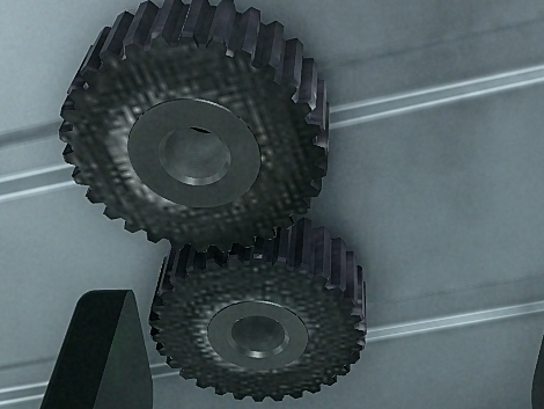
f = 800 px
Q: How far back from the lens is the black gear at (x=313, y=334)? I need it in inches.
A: Roughly 4.6 inches from the viewpoint.
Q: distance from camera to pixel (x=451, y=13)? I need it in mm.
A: I'd say 96 millimeters.
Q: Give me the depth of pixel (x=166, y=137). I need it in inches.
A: It's about 3.9 inches away.
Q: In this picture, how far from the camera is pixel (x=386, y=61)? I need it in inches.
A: Around 4.0 inches.
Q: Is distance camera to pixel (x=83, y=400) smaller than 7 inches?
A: yes
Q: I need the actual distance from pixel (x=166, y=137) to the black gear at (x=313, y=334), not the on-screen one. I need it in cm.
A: ~3.9 centimeters
